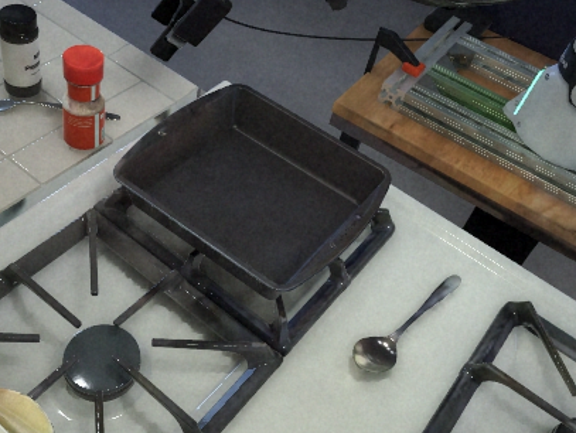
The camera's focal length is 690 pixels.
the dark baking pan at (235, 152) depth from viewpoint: 785 millimeters
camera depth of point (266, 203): 742 millimeters
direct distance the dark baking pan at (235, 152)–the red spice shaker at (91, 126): 165 millimeters
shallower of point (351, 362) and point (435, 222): point (351, 362)
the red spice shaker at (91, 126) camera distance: 750 millimeters
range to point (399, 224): 806 millimeters
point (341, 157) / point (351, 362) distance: 225 millimeters
